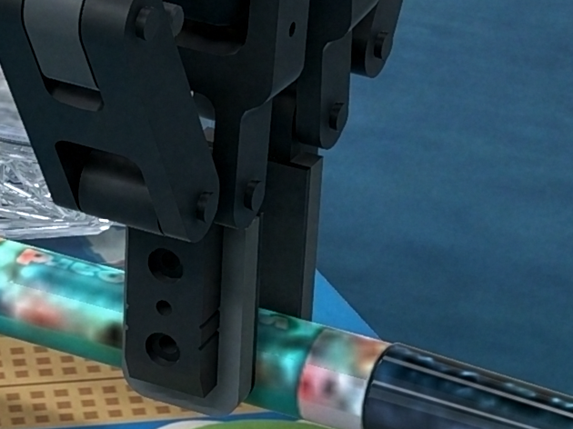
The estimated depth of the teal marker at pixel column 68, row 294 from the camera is 62 cm.
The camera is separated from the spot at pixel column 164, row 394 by 60 cm.
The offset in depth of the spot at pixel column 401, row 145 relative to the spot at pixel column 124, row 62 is 33 cm.
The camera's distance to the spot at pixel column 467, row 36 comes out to 91 cm.
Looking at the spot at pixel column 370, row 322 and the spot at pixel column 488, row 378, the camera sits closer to the spot at pixel column 488, row 378.
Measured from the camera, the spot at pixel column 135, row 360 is 60 cm away.
